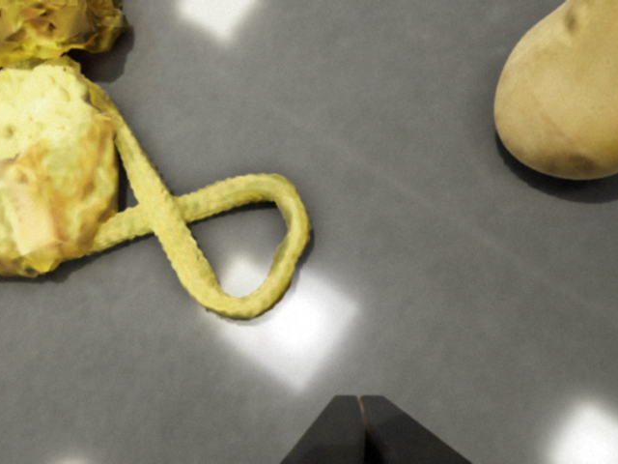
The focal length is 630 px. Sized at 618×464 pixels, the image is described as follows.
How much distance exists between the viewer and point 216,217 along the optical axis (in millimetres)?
275

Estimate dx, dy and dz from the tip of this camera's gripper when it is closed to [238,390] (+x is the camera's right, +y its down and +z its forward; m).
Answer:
(-0.037, 0.030, 0.144)

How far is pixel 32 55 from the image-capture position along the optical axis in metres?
0.280

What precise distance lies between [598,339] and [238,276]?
5.75 inches

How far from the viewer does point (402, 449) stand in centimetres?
8.2

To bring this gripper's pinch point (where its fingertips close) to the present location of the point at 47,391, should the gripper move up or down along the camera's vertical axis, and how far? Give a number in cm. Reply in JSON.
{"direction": "down", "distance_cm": 3.3}

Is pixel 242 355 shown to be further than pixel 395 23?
No

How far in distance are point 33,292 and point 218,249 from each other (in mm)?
84

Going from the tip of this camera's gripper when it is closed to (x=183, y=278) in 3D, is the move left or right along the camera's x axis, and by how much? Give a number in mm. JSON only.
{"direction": "left", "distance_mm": 60}

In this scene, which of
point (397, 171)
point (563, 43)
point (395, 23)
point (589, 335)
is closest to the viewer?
point (563, 43)

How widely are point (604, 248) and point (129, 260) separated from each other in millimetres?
200

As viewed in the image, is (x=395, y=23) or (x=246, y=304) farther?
(x=395, y=23)

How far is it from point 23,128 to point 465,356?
8.42 inches

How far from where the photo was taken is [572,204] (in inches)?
10.31

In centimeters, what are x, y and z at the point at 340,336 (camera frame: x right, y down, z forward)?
(1.3, 4.3, 25.5)

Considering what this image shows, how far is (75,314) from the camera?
10.58 inches

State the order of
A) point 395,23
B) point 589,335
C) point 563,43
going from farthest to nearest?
1. point 395,23
2. point 589,335
3. point 563,43

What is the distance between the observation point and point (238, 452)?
0.806 ft

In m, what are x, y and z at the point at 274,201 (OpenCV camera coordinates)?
(-0.015, -0.013, 0.275)

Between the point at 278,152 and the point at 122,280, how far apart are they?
89 mm

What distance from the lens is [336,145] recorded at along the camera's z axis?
0.918 ft

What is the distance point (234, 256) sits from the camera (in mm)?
269

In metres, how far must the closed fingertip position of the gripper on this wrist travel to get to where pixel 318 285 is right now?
0.154

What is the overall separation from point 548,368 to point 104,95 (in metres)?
0.225

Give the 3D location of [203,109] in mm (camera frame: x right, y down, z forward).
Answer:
(-49, -57, 292)

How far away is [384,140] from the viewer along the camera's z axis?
0.278 meters
